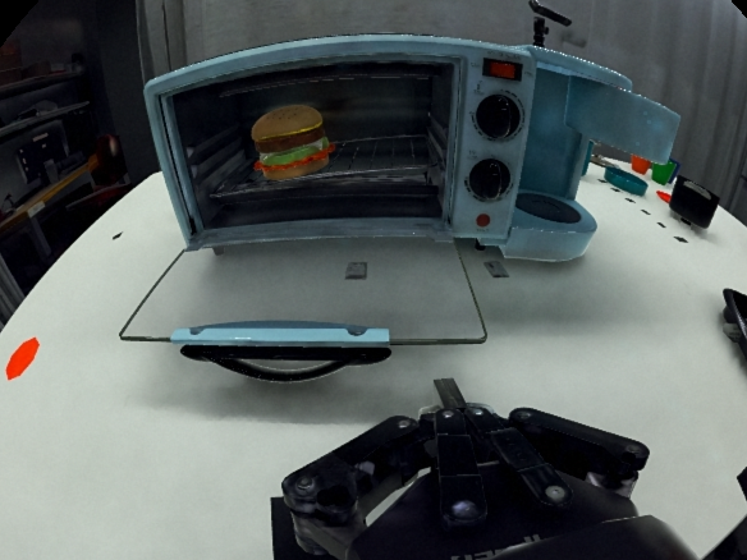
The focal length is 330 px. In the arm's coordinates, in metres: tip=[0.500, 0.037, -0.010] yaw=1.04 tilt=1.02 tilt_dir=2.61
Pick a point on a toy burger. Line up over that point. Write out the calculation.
Toy burger: pixel (276, 133)
Spot straight below the gripper: (437, 418)
Gap right in the image ≈ -0.119 m
Gap up in the image ≈ 0.187 m
Image right, in the arm's axes = (cos(yaw), sin(yaw)) = (cos(1.04), sin(1.04)) = (0.506, 0.862)
Image up, in the arm's axes = (-sin(yaw), cos(yaw)) = (-0.862, 0.506)
Move = gap right × image right + gap up × image up = -0.119 × (0.506, 0.862) + 0.187 × (-0.862, 0.506) = (-0.221, -0.008) m
Target = tip + move = (0.500, 0.037) + (-0.221, -0.008) = (0.279, 0.029) m
Length of the move = √((-0.221)² + (-0.008)²) = 0.221 m
Lined up to begin with (within 0.02 m)? 0.221 ≥ 0.02, so no
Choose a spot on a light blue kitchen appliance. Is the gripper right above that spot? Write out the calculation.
Light blue kitchen appliance: pixel (430, 182)
Spot straight below the gripper: (437, 418)
Gap right in the image ≈ 0.027 m (as if seen from straight overhead; perspective puts the point's pixel left of the landing spot)
Gap up in the image ≈ 0.279 m
Image right, in the arm's axes = (cos(yaw), sin(yaw)) = (cos(1.04), sin(1.04)) = (0.506, 0.862)
Image up, in the arm's axes = (-sin(yaw), cos(yaw)) = (-0.862, 0.506)
Move = gap right × image right + gap up × image up = 0.027 × (0.506, 0.862) + 0.279 × (-0.862, 0.506) = (-0.227, 0.164) m
Target = tip + move = (0.500, 0.037) + (-0.227, 0.164) = (0.273, 0.201) m
Length of the move = √((-0.227)² + 0.164²) = 0.280 m
Lined up (within 0.02 m)? 0.280 ≥ 0.02, so no
